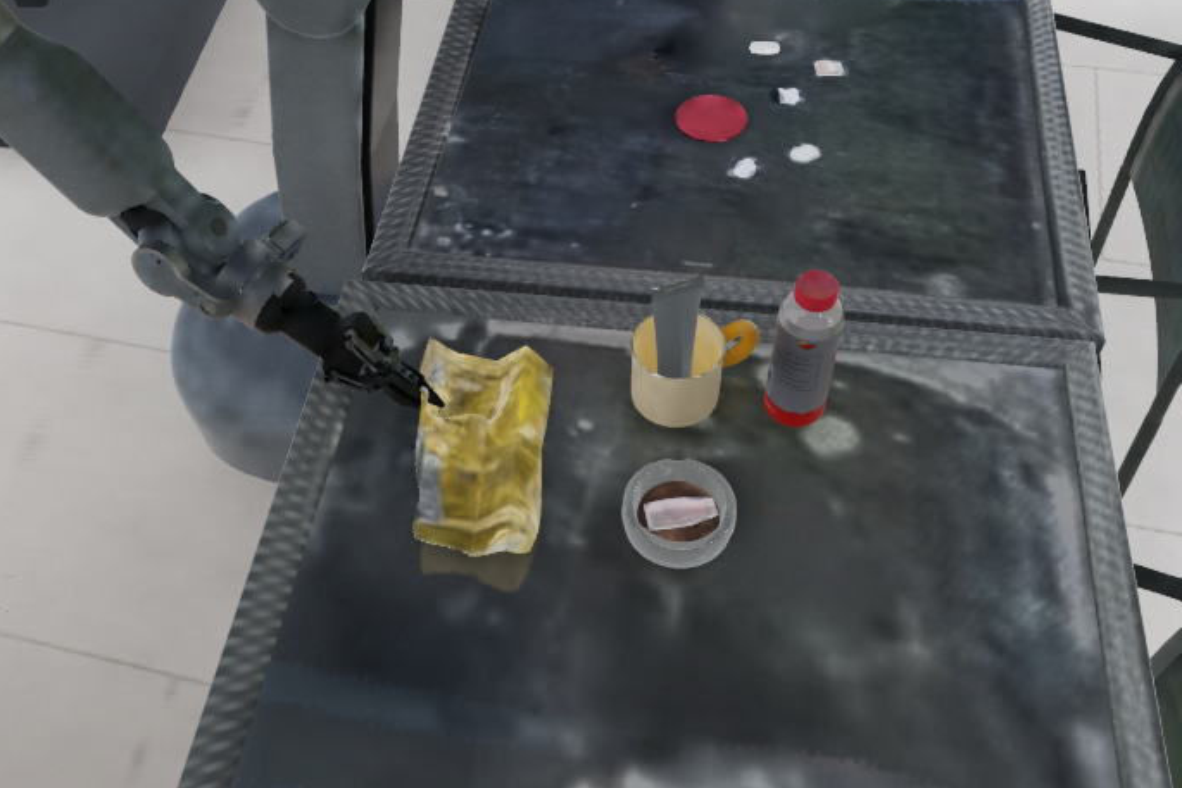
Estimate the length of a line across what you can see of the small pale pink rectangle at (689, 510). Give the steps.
Physical size ≈ 6.7 cm
Edges: (645, 517), (716, 507)
Apparent size = √((716 − 645)² + (517 − 507)²) = 72 px
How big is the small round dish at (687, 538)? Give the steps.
Physical size ≈ 10.5 cm
Edges: (621, 513), (736, 513)
Apparent size = 736 − 621 = 115 px
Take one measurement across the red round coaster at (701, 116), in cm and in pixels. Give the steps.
Physical size ≈ 9.0 cm
Edges: (674, 118), (746, 118)
Apparent size = 746 − 674 = 72 px
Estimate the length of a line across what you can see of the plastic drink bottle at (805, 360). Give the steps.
Physical size ≈ 5.8 cm
Edges: (771, 355), (833, 365)
Apparent size = √((833 − 771)² + (365 − 355)²) = 63 px
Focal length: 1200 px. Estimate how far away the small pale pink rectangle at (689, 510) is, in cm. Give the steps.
Depth = focal length × physical size ÷ apparent size = 1200 × 6.7 ÷ 72 = 111.7 cm
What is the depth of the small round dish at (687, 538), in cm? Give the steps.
Depth = focal length × physical size ÷ apparent size = 1200 × 10.5 ÷ 115 = 109.6 cm
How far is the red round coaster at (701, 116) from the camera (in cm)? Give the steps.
Depth = focal length × physical size ÷ apparent size = 1200 × 9.0 ÷ 72 = 150.0 cm
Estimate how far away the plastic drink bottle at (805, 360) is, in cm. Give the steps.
Depth = focal length × physical size ÷ apparent size = 1200 × 5.8 ÷ 63 = 110.5 cm
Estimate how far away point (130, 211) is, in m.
1.14
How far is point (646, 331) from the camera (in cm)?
120.5
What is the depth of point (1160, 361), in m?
1.59
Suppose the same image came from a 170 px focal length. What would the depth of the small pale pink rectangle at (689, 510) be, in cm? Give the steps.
Depth = focal length × physical size ÷ apparent size = 170 × 6.7 ÷ 72 = 15.8 cm
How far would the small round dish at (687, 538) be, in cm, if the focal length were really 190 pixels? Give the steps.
Depth = focal length × physical size ÷ apparent size = 190 × 10.5 ÷ 115 = 17.3 cm
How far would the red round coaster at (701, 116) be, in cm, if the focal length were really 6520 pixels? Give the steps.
Depth = focal length × physical size ÷ apparent size = 6520 × 9.0 ÷ 72 = 815.0 cm
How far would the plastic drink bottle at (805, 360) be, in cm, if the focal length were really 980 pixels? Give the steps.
Depth = focal length × physical size ÷ apparent size = 980 × 5.8 ÷ 63 = 90.2 cm
